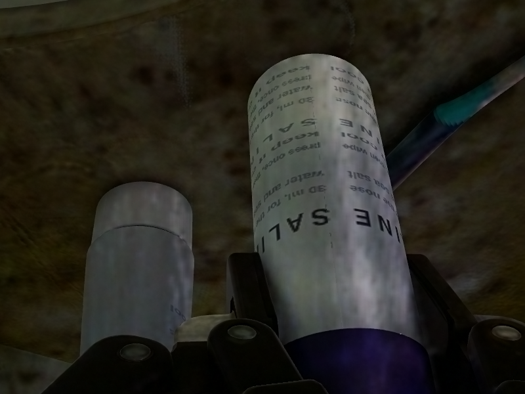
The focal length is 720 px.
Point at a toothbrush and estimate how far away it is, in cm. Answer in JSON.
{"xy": [466, 105], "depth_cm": 21.4}
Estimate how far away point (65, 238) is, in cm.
26.7
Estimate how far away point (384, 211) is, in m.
0.161
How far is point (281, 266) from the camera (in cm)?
15.2
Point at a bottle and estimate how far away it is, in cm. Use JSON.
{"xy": [319, 144], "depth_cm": 16.8}
